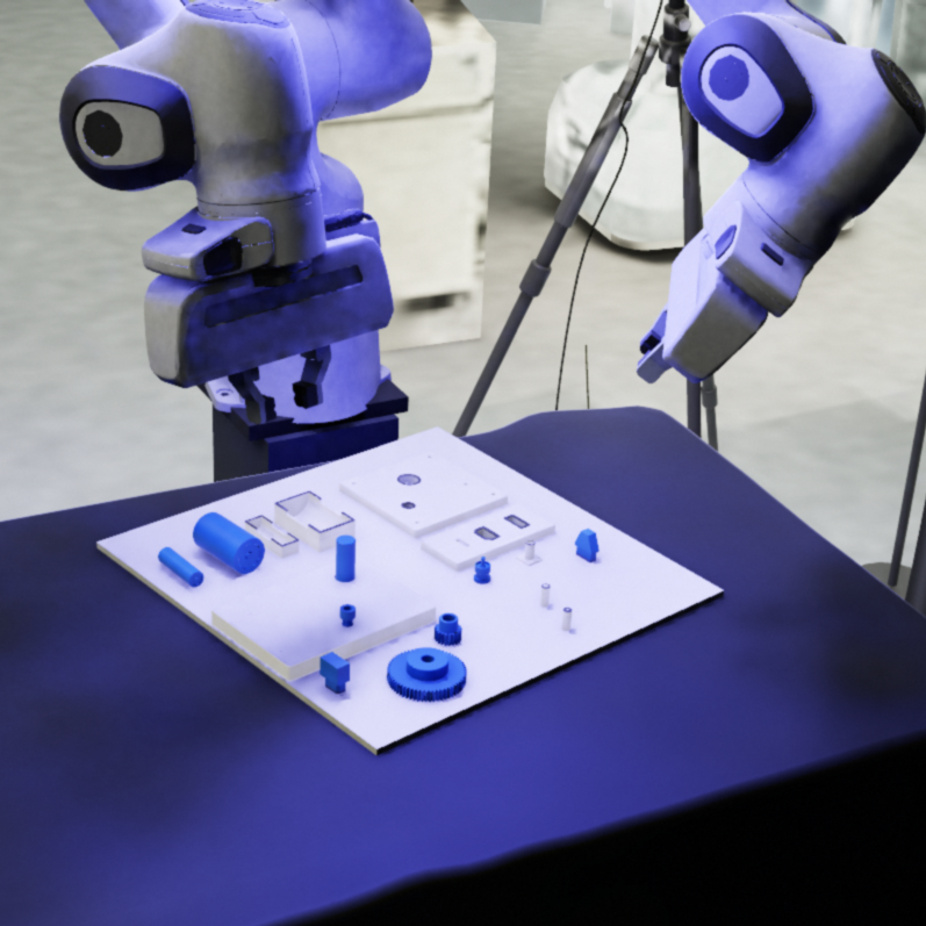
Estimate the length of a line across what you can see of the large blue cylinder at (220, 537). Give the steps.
True span ≈ 6.6 cm
Edges: (196, 522), (261, 563)
Span in the image = √((261 - 196)² + (563 - 522)²) = 77 px
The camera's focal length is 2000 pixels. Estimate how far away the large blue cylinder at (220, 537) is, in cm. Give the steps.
Distance = focal length · true span / span in the image = 2000 · 6.6 / 77 = 171.4 cm
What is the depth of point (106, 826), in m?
1.40
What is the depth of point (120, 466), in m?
3.40
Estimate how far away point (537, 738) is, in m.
1.53
